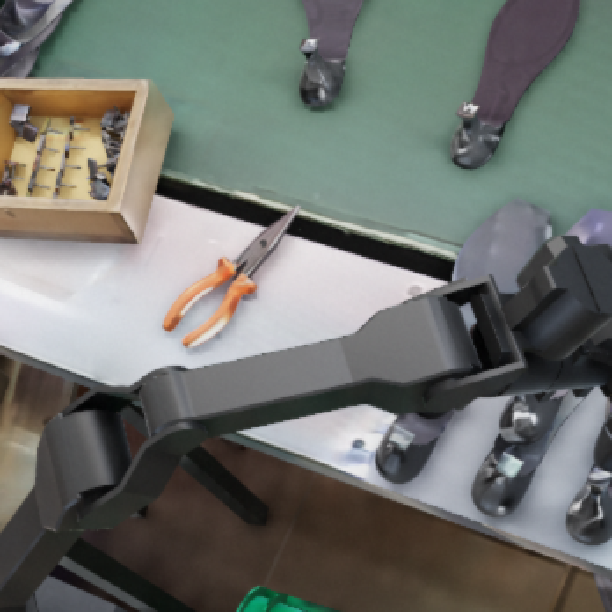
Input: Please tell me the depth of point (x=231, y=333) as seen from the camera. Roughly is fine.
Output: 1.4 metres
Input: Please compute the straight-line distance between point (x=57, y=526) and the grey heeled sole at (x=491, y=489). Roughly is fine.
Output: 0.4 metres
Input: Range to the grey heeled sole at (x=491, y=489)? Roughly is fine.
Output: 1.2 metres
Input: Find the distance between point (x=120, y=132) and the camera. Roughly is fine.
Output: 1.5 metres
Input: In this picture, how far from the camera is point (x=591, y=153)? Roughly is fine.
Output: 1.4 metres
